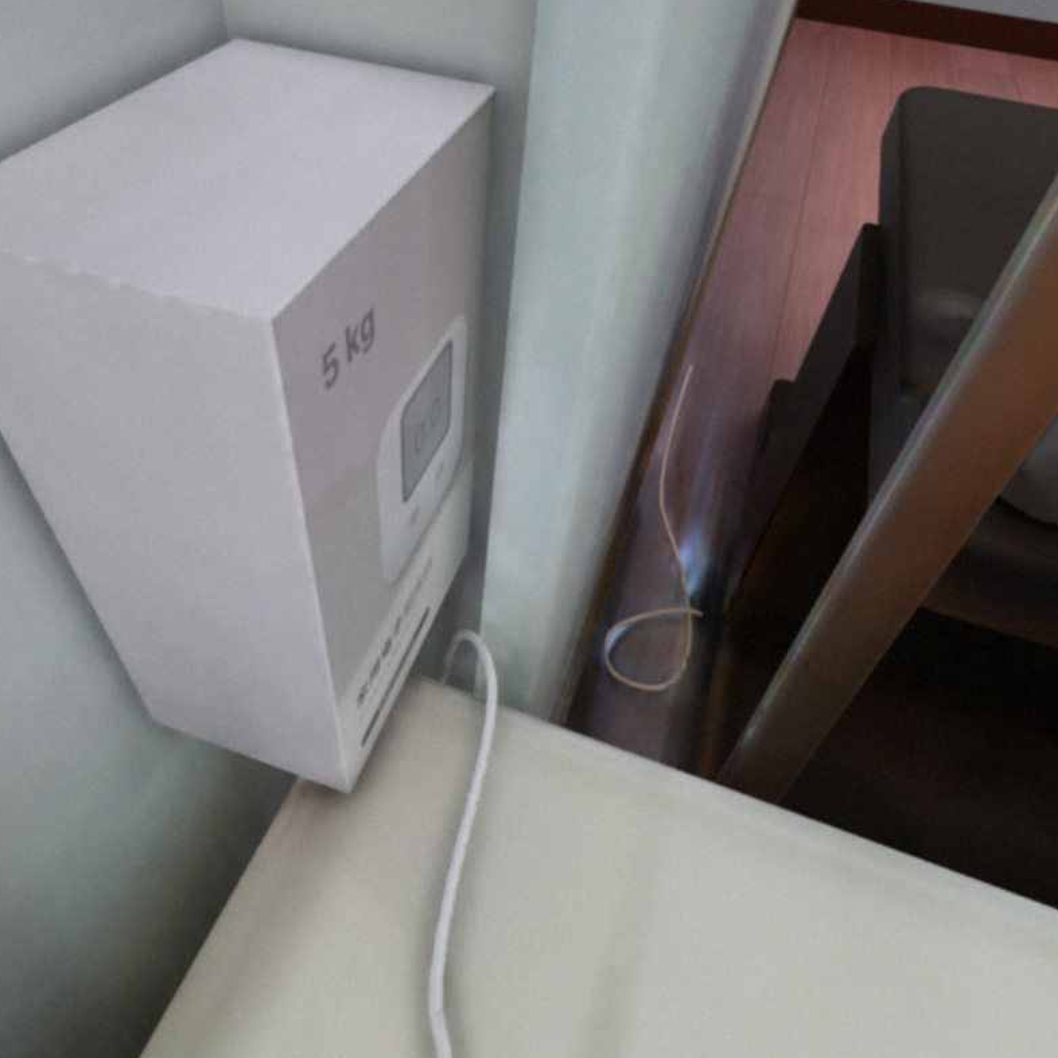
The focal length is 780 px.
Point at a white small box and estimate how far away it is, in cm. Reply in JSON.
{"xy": [242, 543], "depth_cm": 16.4}
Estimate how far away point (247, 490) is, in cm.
15.0
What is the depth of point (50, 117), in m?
0.16
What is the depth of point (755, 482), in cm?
82.8
